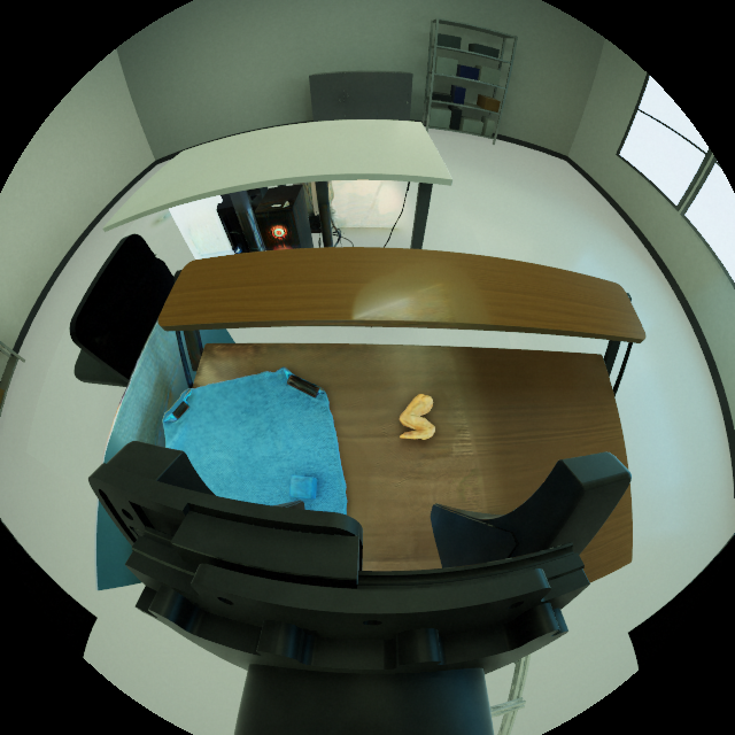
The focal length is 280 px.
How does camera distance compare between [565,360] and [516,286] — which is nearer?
[516,286]

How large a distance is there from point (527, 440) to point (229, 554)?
44.2 centimetres

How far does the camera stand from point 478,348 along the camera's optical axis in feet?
1.460

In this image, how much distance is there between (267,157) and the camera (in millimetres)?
858

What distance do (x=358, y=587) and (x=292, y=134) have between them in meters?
1.569

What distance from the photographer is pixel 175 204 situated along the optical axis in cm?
76.6

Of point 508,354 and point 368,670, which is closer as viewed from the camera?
point 368,670

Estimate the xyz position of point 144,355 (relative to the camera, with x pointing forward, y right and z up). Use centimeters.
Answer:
(39.9, -40.9, 2.2)

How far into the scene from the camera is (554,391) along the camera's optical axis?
0.408 metres

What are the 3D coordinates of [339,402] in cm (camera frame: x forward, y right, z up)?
(40.4, -4.1, -5.1)

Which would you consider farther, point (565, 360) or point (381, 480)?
point (565, 360)

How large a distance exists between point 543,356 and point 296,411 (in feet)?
1.419

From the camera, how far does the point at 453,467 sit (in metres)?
0.359

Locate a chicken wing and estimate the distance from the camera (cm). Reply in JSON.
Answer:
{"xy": [423, 428], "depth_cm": 36.9}

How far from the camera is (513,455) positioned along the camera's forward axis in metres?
0.363

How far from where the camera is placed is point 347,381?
419 millimetres

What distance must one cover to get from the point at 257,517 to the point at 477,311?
338 mm

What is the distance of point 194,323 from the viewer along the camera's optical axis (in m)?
0.320
